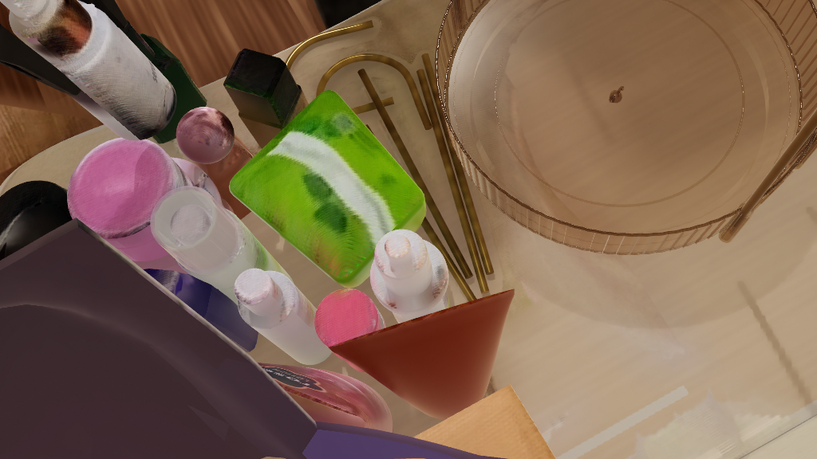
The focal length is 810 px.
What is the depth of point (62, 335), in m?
0.222
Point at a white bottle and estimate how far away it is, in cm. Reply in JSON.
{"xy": [122, 66], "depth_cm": 37.9}
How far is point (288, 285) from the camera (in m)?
0.428
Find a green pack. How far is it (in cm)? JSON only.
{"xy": [341, 208], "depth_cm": 45.8}
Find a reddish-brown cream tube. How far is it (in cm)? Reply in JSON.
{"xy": [440, 385], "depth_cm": 40.7}
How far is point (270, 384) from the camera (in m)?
0.181
